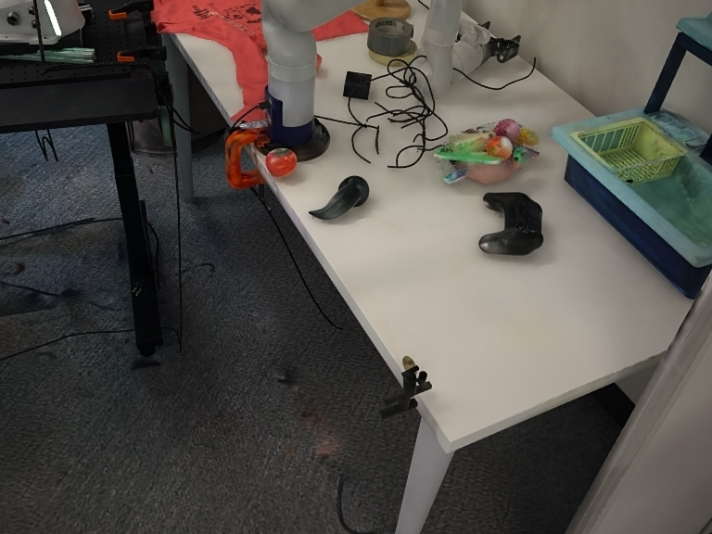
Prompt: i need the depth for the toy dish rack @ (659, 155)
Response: 1.4 m

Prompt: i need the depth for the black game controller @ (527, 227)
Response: 1.3 m

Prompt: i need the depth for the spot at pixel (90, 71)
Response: 1.5 m

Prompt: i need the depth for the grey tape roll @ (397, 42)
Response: 1.7 m

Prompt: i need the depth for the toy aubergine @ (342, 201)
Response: 1.3 m

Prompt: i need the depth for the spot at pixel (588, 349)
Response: 1.2 m

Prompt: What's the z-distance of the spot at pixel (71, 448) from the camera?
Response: 1.8 m

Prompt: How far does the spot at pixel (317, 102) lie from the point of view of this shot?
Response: 1.6 m

